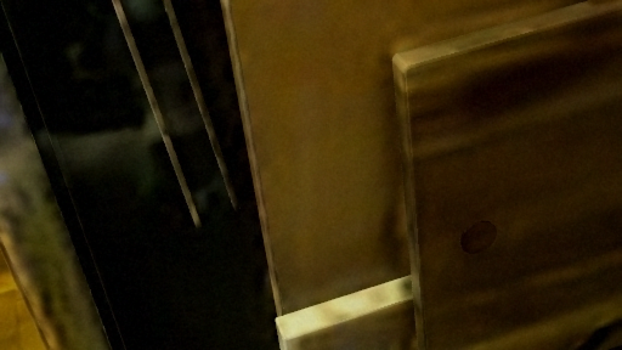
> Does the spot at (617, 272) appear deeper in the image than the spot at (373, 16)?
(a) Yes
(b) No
a
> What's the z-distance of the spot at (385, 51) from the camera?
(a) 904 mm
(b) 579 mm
b
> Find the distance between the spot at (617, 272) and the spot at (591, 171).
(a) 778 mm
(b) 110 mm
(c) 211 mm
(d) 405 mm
b
